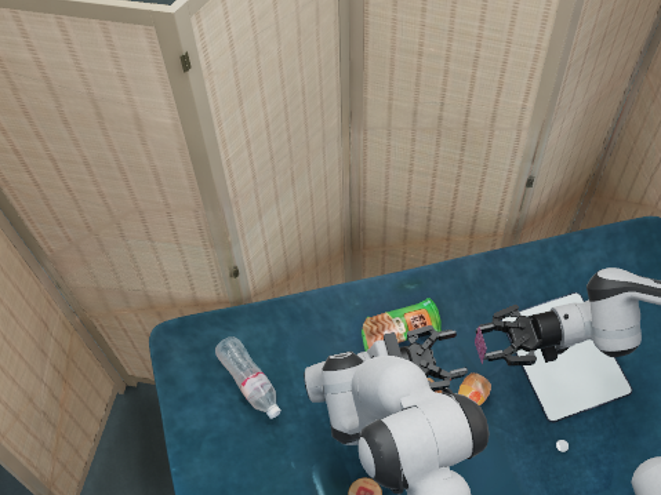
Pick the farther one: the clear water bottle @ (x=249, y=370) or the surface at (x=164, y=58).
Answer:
clear water bottle @ (x=249, y=370)
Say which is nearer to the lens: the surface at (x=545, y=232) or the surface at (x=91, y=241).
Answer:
surface at (x=91, y=241)
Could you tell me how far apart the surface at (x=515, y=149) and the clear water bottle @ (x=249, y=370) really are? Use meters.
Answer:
0.85
